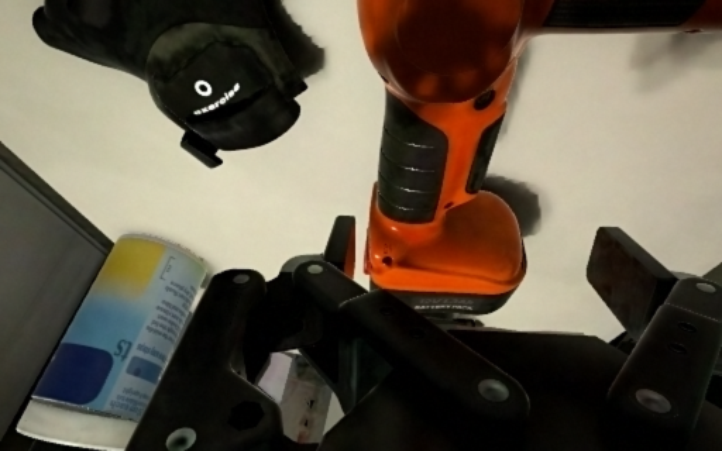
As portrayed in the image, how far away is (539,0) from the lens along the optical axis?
0.131 m

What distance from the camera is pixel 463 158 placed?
205 millimetres

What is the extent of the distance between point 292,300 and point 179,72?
0.162 metres

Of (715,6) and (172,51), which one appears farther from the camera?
(172,51)

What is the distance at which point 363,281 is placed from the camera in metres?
0.480

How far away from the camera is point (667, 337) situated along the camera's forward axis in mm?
84

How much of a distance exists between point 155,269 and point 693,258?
50.1cm

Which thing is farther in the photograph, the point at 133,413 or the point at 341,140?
the point at 133,413

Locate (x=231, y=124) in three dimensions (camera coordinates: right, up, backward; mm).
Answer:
(-65, 51, -215)

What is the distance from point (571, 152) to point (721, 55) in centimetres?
8.1

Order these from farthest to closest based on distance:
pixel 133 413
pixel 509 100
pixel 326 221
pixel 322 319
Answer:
1. pixel 133 413
2. pixel 326 221
3. pixel 509 100
4. pixel 322 319

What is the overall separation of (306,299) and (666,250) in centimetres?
32.1

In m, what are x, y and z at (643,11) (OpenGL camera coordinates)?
(0.088, 0.066, -0.133)

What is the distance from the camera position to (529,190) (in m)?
0.294

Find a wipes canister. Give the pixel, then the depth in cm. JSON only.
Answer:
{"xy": [126, 346], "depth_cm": 43.5}

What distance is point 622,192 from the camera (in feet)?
0.910

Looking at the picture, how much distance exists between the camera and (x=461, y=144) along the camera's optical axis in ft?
0.645

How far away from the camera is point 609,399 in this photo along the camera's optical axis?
7.2 cm
